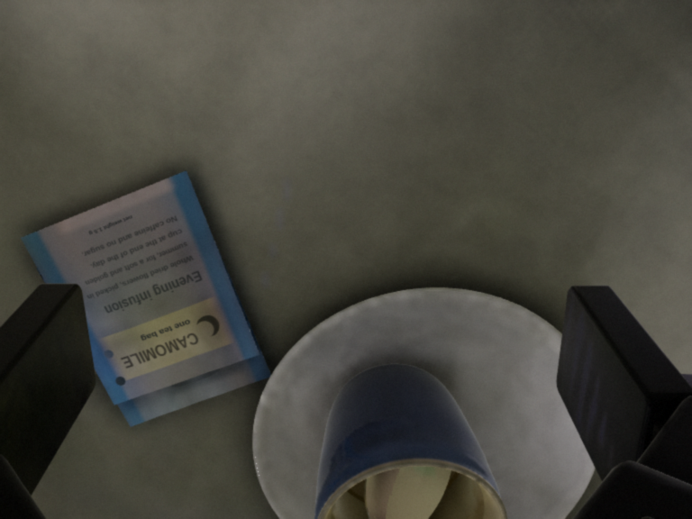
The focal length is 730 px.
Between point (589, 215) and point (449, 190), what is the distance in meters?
0.055

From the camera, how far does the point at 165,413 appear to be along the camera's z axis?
302 mm

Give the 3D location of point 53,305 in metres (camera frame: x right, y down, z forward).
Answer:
(-0.048, 0.007, 0.119)

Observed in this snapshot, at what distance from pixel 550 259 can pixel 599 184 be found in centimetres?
3.4

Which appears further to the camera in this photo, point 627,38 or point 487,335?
point 487,335

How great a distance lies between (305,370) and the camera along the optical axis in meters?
0.285

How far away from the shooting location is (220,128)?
263mm

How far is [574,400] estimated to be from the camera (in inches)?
4.90

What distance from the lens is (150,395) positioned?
0.980 feet

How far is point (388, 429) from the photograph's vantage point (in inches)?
9.36

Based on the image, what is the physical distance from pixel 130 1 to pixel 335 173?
92 millimetres

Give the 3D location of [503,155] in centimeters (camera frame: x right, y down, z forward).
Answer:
(5.8, -3.8, 26.7)

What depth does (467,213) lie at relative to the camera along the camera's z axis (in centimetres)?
27.5

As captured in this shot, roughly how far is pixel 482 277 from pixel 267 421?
0.102 m

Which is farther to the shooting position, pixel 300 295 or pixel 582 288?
pixel 300 295

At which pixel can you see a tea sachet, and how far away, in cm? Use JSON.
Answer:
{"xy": [131, 284], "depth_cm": 27.8}

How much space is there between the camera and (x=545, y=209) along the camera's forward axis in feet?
0.902
